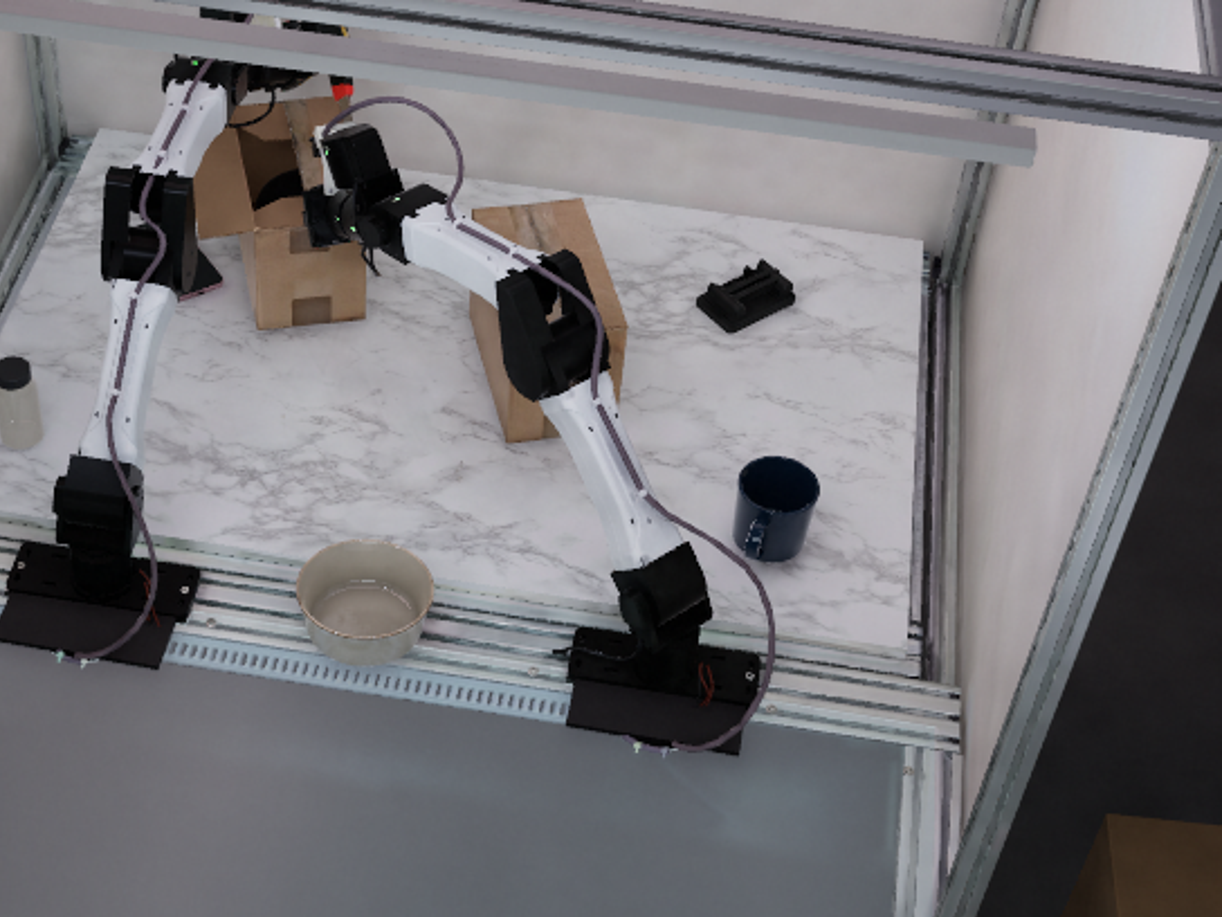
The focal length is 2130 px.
**Question:** Would you say the beige bowl is wider than 0.8 feet?
(a) Yes
(b) No
**Answer:** b

**Question:** I'm wondering whether the dark blue mug is less wide than 0.2 feet.
(a) No
(b) Yes
**Answer:** a

